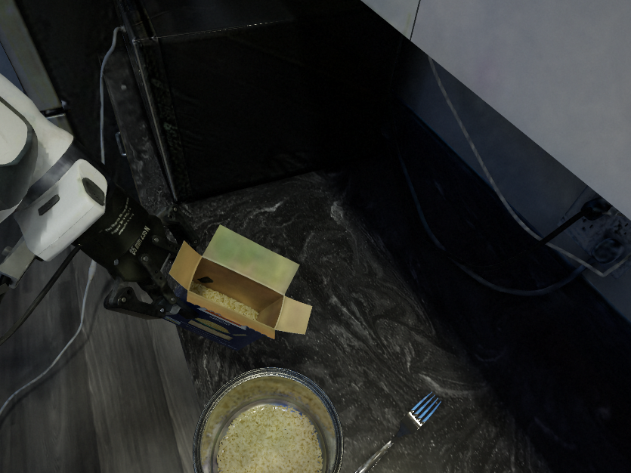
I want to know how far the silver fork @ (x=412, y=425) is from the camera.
61.6 centimeters
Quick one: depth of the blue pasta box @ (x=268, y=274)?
50.1 centimeters
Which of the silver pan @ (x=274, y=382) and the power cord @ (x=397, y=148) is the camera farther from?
the power cord
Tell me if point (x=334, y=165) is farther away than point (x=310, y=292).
yes
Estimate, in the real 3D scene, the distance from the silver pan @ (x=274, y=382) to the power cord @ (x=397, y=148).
61.3 centimeters
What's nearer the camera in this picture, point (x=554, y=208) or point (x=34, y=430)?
point (x=554, y=208)
